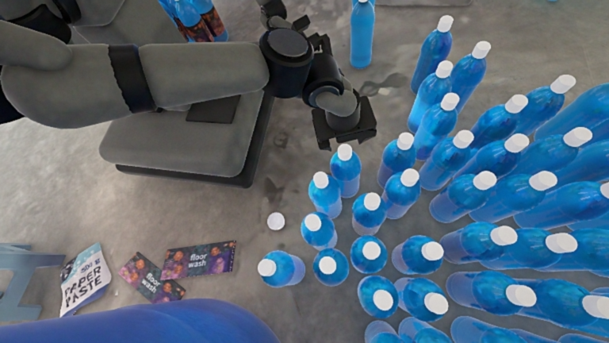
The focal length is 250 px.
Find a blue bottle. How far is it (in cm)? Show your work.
Position in the image: (363, 33)
Opposite edges: (362, 2), (362, 68)
Size in pixels = 68 - 2 = 66 px
Physical size ≈ 22.6 cm
Depth = focal length · physical size / size in pixels = 250 · 22.6 / 66 = 85.6 cm
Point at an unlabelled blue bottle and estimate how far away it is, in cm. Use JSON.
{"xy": [293, 275], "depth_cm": 55.6}
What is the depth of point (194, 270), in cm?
75.7
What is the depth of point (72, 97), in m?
0.209
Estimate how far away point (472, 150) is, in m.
0.670
